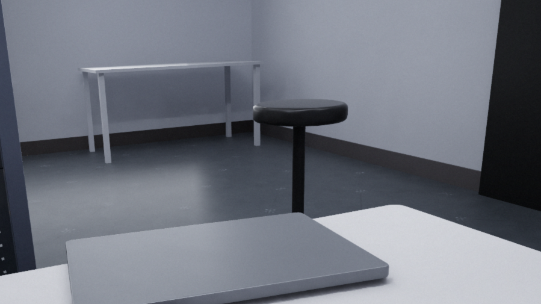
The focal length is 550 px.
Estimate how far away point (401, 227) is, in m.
0.838
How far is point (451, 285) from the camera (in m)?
0.640
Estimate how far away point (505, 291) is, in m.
0.621
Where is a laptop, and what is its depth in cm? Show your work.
Location: (206, 276)
Endpoints: (69, 284), (361, 247)
Apparent size = sqrt((361 - 69)**2 + (284 - 247)**2) = 294 px
Physical size ~ 36.7 cm
Depth = focal length * physical size / apparent size = 550 * 36.7 / 294 = 68.7 cm
